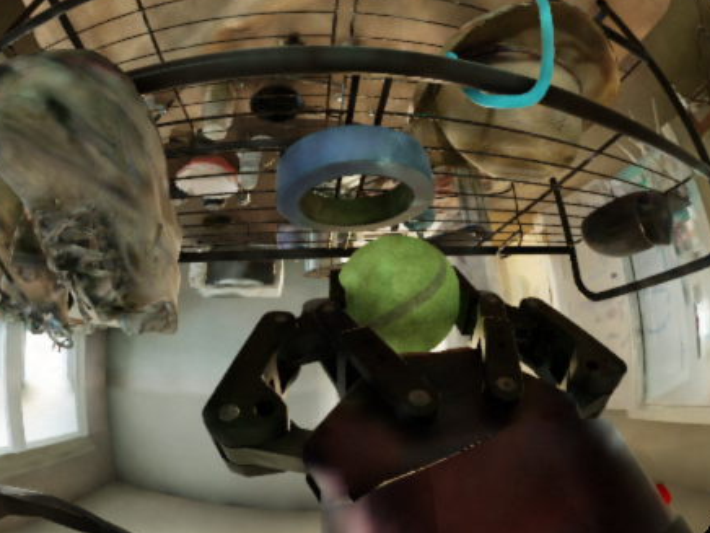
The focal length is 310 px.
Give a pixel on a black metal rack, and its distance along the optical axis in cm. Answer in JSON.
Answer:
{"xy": [163, 79], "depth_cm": 10.3}

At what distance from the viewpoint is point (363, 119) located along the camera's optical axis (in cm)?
57.8

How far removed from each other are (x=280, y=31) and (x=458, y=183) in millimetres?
371

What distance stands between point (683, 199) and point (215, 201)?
7.186 feet

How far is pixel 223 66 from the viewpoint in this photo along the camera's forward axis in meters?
0.106

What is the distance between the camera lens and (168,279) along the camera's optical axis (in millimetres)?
213

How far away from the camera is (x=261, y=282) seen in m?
1.132

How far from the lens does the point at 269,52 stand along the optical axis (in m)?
0.108

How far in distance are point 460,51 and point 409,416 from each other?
344 millimetres

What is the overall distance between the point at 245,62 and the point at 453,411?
5.87 inches

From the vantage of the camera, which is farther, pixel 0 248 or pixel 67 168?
pixel 0 248

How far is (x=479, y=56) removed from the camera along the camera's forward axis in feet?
0.846

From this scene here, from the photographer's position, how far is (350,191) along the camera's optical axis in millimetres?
858

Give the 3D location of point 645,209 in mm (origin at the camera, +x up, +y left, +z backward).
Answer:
(57, -302, -220)

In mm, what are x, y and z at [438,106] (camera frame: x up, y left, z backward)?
(191, -102, -332)

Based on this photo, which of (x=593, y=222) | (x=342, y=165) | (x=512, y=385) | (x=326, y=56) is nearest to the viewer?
(x=512, y=385)

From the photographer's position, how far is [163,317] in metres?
0.249

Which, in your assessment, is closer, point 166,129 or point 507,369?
point 507,369
